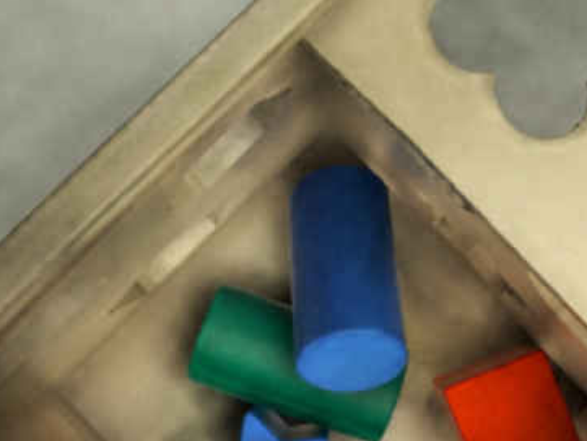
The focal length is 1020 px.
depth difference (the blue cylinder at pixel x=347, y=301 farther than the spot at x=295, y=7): 7.8cm
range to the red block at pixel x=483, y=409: 27.8cm
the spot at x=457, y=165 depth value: 19.9cm
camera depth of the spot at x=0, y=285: 19.0cm
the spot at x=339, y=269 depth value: 27.7cm
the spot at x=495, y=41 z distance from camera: 33.4cm
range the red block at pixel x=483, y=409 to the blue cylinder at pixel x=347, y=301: 5.0cm
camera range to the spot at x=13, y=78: 34.1cm
